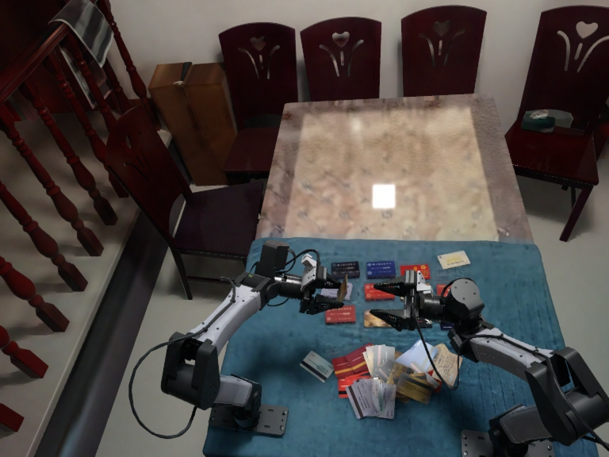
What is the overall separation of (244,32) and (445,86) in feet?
3.571

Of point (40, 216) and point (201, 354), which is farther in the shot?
point (40, 216)

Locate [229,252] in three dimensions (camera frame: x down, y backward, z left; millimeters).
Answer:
(107, -1995, 331)

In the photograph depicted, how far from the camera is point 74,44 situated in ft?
6.303

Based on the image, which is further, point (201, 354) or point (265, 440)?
point (265, 440)

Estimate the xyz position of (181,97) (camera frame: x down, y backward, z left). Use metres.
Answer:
(-0.725, -2.493, 0.681)

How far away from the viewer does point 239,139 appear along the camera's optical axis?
2558 millimetres

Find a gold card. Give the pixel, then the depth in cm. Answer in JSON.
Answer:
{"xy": [421, 390], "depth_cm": 114.9}

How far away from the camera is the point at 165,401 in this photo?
202.3 centimetres

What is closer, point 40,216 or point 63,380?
point 63,380

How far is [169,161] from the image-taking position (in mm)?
2121

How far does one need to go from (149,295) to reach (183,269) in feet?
1.194

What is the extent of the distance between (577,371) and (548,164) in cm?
166.5

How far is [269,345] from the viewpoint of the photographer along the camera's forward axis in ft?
4.244

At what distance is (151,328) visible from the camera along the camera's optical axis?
7.515ft

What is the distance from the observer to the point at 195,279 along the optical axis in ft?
7.362

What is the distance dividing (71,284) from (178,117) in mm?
1143

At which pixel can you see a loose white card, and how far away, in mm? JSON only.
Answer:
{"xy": [315, 364], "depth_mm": 1236}

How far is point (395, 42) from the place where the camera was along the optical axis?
2.422 meters
